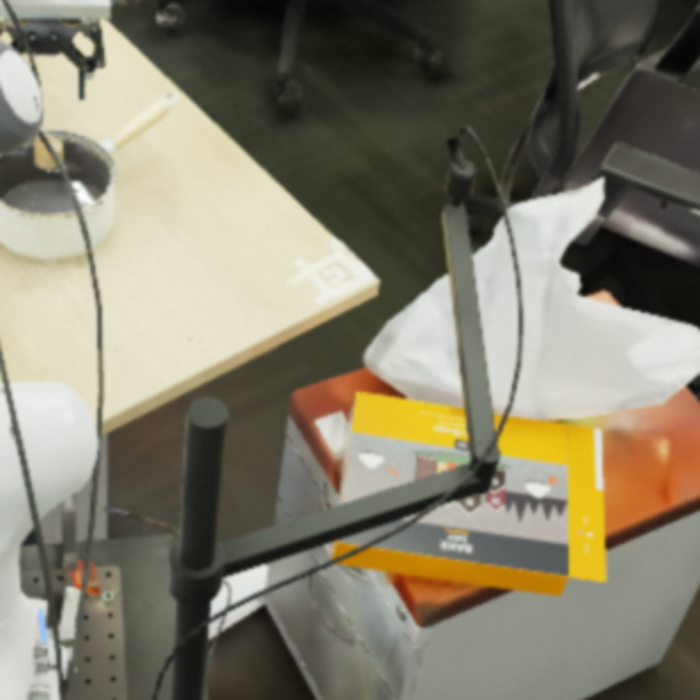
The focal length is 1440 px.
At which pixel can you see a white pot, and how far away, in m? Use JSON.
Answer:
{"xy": [30, 229], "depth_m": 1.869}

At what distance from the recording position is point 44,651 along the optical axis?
1.414 m

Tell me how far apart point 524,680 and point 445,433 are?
0.464 meters

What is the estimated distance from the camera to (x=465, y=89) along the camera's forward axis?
3483 millimetres

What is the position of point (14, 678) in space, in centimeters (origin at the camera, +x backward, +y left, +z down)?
(-137.2, 30.7, 30.1)

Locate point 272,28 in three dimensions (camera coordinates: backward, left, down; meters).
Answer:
(-3.555, 0.191, -0.796)

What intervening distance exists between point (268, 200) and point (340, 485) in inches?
16.42

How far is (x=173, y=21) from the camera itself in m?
3.455

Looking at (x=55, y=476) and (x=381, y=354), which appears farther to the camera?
(x=381, y=354)

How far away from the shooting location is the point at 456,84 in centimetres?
349.1

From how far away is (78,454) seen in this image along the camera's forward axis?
121.2 cm

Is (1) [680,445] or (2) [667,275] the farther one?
(2) [667,275]

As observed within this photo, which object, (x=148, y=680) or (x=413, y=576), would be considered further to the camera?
(x=413, y=576)

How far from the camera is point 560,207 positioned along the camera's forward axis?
1.962 meters

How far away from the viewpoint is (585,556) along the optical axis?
186.7 cm

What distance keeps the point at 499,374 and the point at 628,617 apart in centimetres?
51.5

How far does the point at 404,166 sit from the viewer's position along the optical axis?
128.55 inches

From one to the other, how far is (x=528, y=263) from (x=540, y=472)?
0.282 meters
